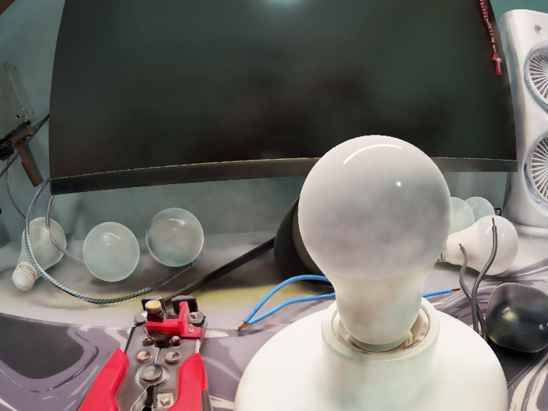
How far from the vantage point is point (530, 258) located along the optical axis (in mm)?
235

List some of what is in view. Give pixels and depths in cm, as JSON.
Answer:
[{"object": "dark earbud case", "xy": [516, 326], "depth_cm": 11.4}, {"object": "blue wire", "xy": [277, 309], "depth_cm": 18.7}, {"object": "light bulb", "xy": [118, 249], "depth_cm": 22.5}]

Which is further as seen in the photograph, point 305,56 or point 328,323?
point 305,56

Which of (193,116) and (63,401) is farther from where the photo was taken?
(193,116)

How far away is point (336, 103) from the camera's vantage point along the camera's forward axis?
0.771 feet

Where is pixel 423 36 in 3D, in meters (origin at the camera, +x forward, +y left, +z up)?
(0.239, -0.162, 0.183)

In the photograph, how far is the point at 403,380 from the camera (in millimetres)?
82

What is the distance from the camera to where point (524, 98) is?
270 mm

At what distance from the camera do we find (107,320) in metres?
0.185

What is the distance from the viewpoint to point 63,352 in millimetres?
138

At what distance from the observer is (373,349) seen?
93mm

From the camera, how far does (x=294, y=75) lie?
8.93 inches

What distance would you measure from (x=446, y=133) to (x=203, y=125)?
24.4 centimetres

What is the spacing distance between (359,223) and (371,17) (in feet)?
0.862

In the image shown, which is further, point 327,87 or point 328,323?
point 327,87

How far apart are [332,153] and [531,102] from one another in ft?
1.347

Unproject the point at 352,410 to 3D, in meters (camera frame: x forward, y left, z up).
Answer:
(0.089, -0.031, -0.082)

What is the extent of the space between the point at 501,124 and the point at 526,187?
0.366ft
